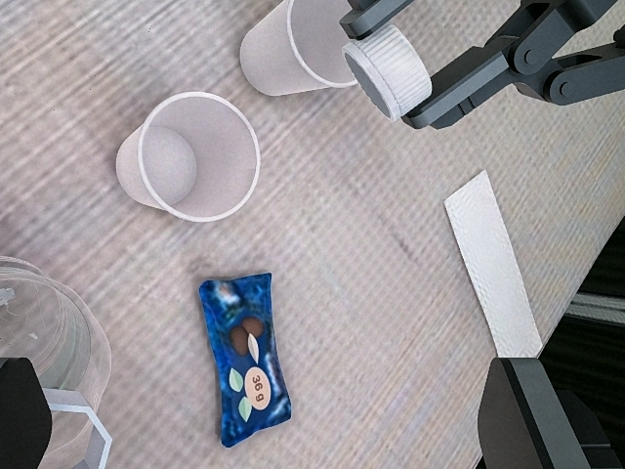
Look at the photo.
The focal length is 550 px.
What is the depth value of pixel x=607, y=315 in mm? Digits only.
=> 1115
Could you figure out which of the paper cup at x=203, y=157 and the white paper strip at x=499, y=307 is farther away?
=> white paper strip
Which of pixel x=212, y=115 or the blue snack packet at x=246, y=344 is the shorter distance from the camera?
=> pixel x=212, y=115
